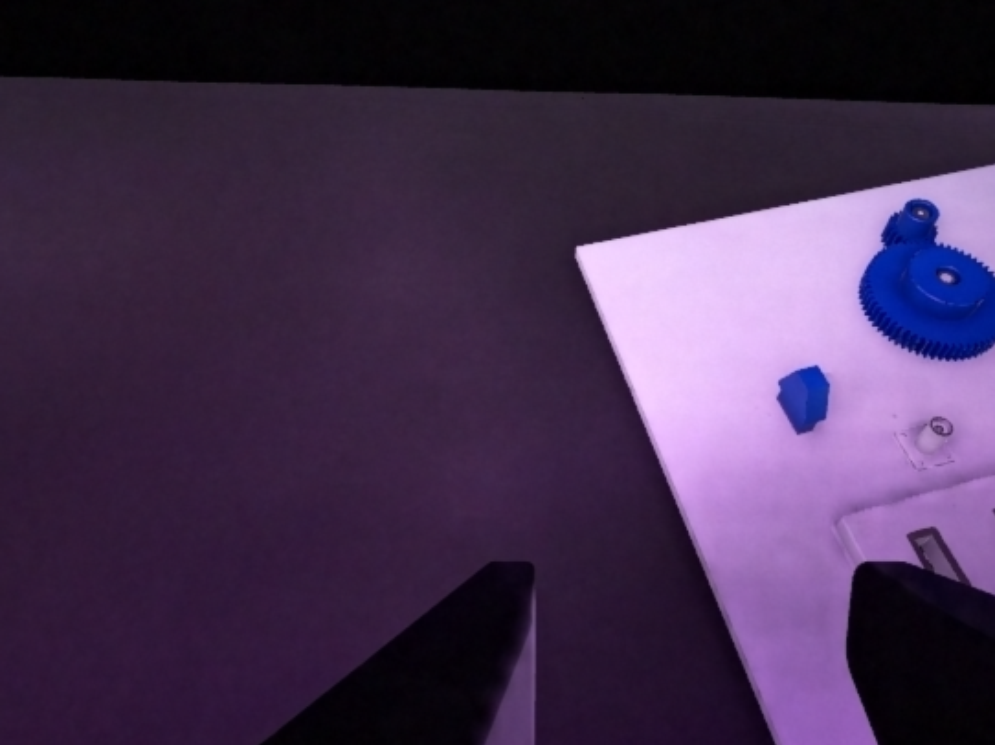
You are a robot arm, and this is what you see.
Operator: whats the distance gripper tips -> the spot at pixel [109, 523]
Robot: about 28.3 cm
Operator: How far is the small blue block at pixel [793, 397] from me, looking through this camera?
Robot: about 30.0 cm
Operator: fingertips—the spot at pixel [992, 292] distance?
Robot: about 33.0 cm
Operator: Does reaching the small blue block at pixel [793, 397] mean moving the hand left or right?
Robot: right
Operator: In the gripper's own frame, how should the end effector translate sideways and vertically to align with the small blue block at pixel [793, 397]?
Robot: 8.5 cm right, then 3.8 cm down
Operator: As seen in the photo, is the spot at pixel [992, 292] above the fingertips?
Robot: yes
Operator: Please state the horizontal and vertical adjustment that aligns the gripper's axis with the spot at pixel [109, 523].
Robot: 17.6 cm left, then 8.2 cm down
